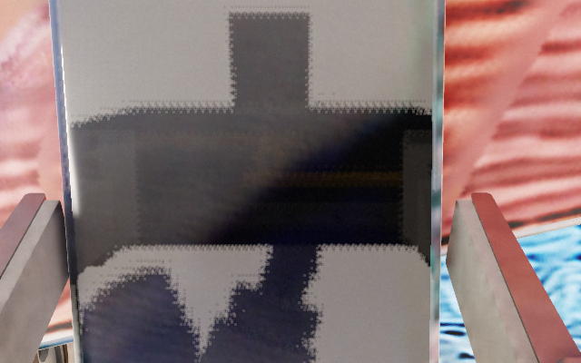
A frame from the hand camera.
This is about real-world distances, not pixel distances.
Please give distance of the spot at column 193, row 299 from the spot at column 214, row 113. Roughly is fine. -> 4 cm.
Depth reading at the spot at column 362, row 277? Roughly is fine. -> 14 cm.
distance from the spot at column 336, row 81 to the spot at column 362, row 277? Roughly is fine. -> 4 cm.
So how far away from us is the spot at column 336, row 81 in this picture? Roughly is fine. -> 12 cm.
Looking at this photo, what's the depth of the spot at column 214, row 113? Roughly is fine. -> 12 cm.
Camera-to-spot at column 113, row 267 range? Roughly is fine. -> 13 cm.
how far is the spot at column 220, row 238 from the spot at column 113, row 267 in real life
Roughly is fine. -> 2 cm.
